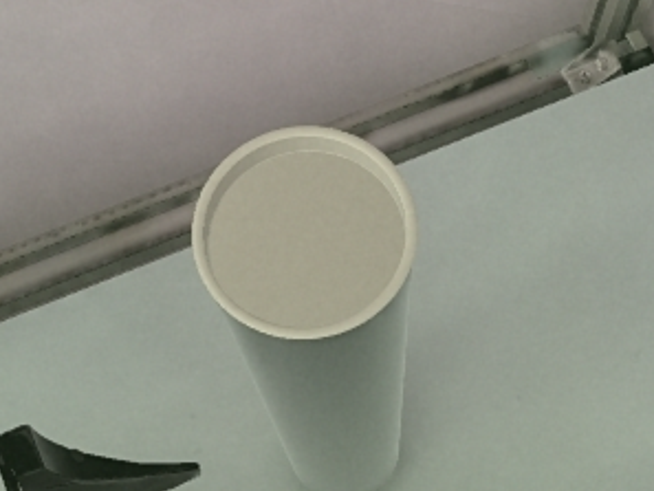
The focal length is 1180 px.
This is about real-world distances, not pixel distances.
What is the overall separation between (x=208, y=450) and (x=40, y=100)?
0.24m

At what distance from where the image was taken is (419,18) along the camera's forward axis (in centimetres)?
77.2

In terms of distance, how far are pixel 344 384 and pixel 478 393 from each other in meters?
0.33

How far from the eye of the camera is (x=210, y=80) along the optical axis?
73.8 centimetres

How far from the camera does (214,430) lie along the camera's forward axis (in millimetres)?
741

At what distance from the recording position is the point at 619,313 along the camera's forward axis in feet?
2.48

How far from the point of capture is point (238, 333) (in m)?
0.39

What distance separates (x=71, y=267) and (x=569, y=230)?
343mm

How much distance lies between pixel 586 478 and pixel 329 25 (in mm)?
315

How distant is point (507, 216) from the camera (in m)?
0.78

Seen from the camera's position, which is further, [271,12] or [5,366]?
[5,366]

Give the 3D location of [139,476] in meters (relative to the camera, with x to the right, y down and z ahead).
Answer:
(-0.085, 0.105, 0.535)

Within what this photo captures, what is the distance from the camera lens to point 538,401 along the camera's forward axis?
73.9cm

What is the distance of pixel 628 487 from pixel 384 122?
303 mm

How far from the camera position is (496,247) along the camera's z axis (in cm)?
77.3

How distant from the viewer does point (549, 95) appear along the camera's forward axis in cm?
85.8

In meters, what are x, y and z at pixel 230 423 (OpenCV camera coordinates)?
(-0.061, 0.112, 0.742)

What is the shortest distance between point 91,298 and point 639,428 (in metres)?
0.35

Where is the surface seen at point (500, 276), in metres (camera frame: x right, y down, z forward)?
(0.111, 0.019, 0.766)

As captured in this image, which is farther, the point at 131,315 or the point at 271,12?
the point at 131,315
